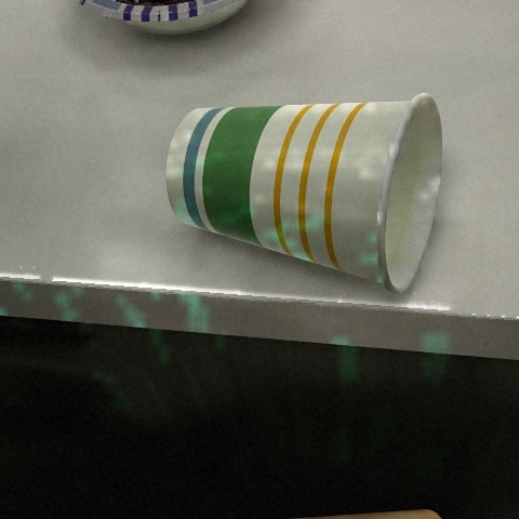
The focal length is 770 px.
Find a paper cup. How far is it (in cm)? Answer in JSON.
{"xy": [382, 193], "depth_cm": 30.3}
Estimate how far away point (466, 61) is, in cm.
45.3
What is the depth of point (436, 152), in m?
0.371
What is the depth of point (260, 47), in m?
0.482
